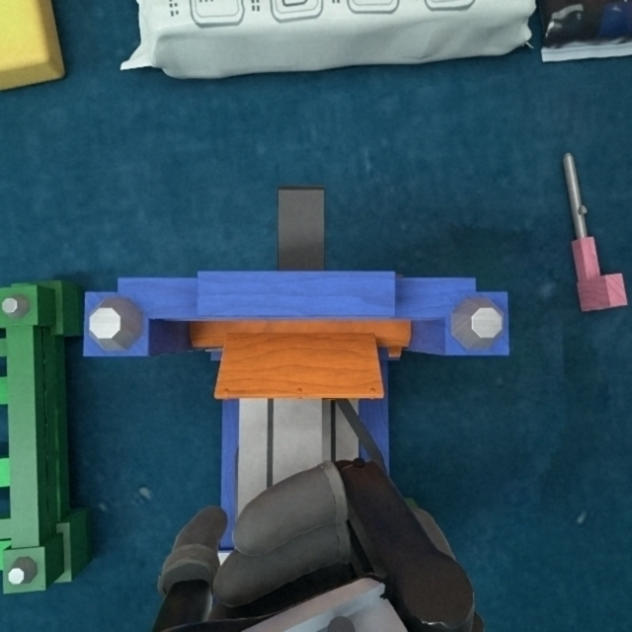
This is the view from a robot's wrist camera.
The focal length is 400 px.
### Need to know how much deeper the spot at pixel x=97, y=137 is than the spot at pixel x=255, y=403.
A) 16.4 centimeters B) 23.8 centimeters C) 11.3 centimeters
A) 16.4 centimeters

### How far from the camera would you say the spot at pixel x=257, y=522 is?
A) 11.9 centimeters B) 7.5 centimeters C) 18.8 centimeters
A) 11.9 centimeters

### Under 52 centimeters from the camera, the spot at pixel x=57, y=281?
A) No B) Yes
B) Yes

### Depth reading at the spot at pixel x=216, y=150?
A) 92.0 centimeters B) 36.3 centimeters C) 57.8 centimeters
B) 36.3 centimeters

### distance from camera to the pink l-shaped block at x=589, y=293?
A) 34.4 centimeters B) 23.7 centimeters
A) 34.4 centimeters

### How far from the camera would you say the spot at pixel x=31, y=58 is?
A) 9.3 centimeters B) 17.7 centimeters C) 33.7 centimeters D) 4.9 centimeters
C) 33.7 centimeters

